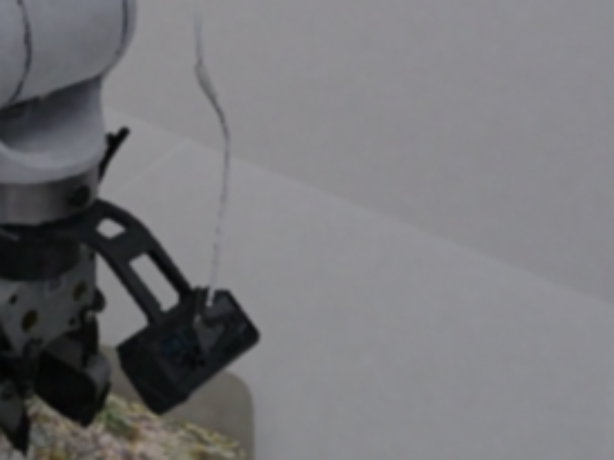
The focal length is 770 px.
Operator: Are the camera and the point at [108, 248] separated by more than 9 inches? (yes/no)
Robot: yes
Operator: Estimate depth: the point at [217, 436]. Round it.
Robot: 21 inches
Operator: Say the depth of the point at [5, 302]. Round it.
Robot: 15 inches
